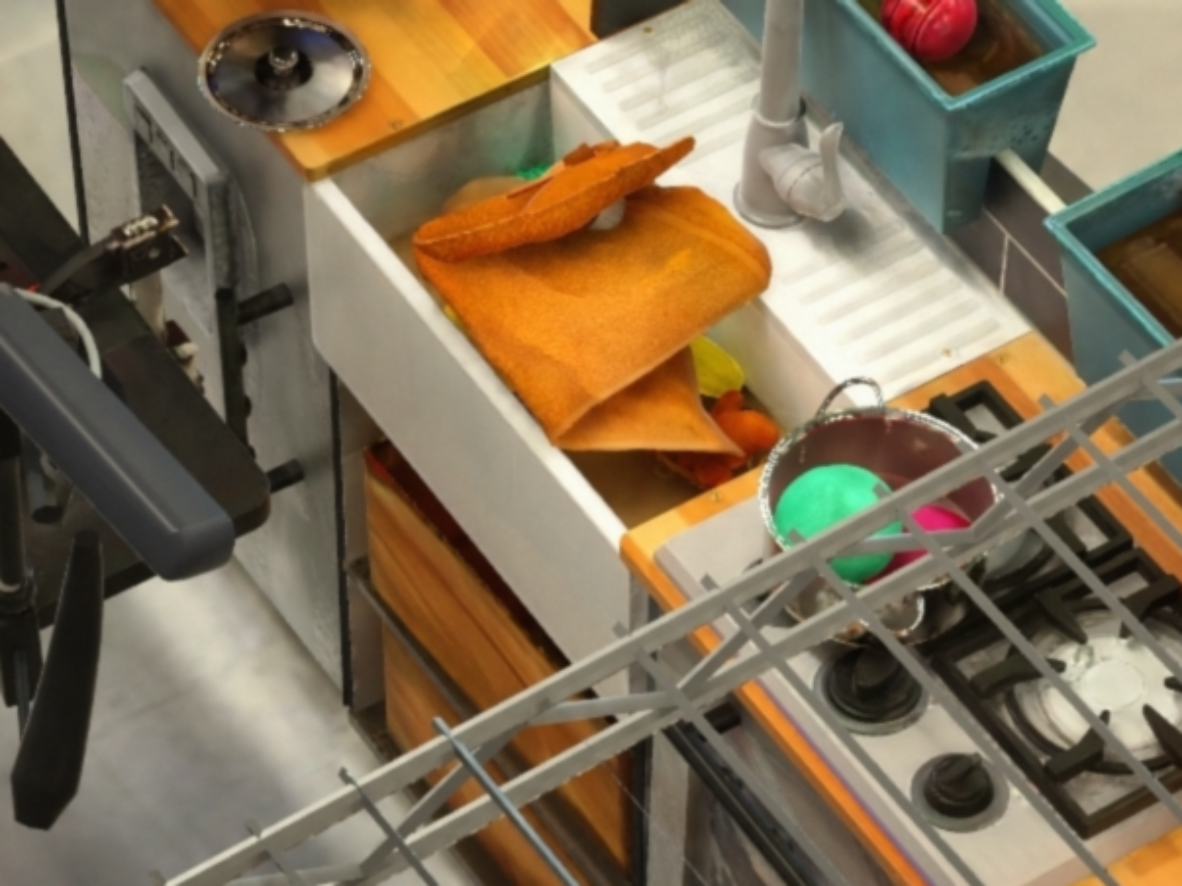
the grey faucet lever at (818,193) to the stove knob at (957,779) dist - 1.3 feet
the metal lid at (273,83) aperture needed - 0.3 feet
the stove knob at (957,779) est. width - 0.1 feet
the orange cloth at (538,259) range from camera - 9.0 feet
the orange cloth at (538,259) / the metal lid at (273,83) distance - 0.7 feet
